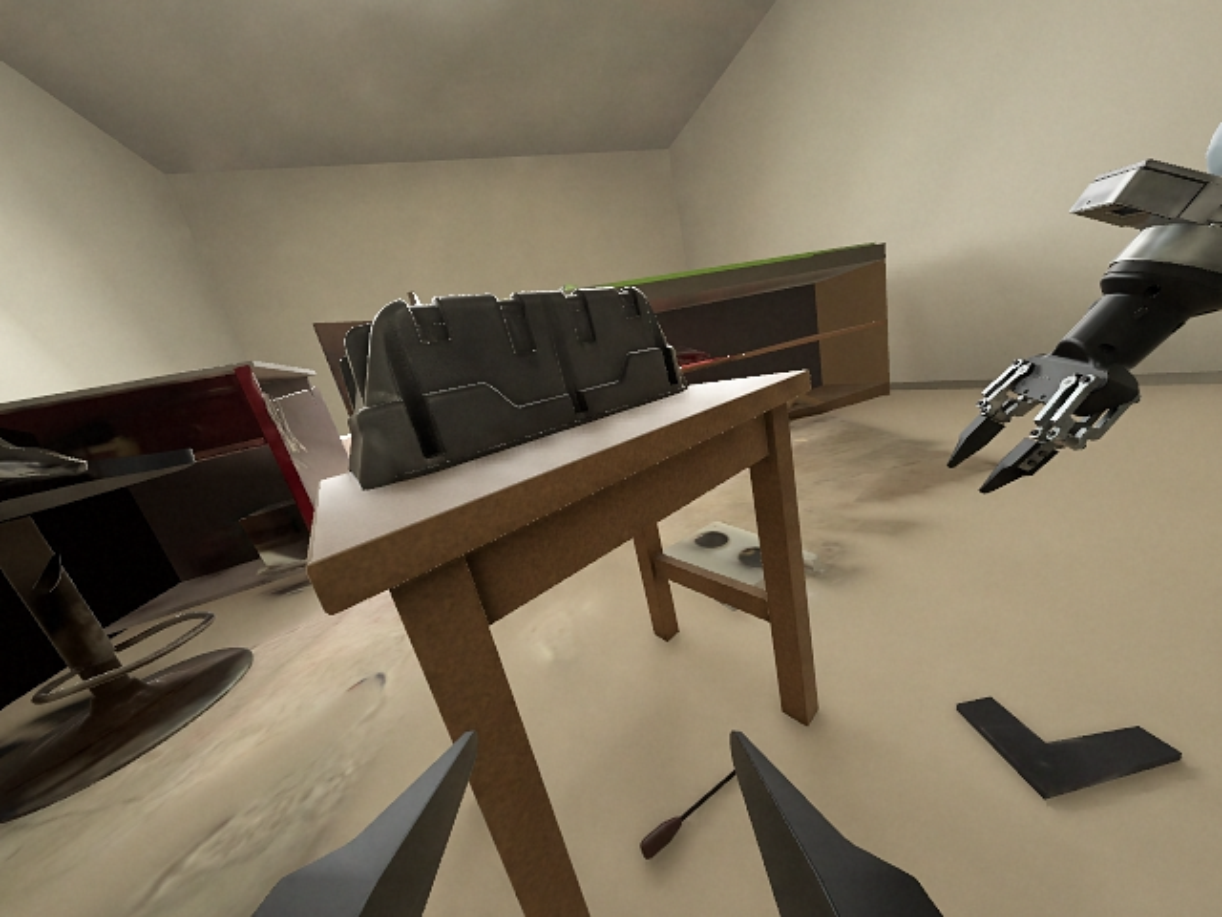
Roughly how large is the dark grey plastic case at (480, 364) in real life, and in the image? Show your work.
Actual size ≈ 32.0 cm
Edges: (351, 407), (652, 309)
Size in the image = √((652 - 351)² + (407 - 309)²) = 317 px
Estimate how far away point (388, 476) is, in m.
0.264
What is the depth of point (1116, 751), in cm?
37.9
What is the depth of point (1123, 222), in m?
0.279
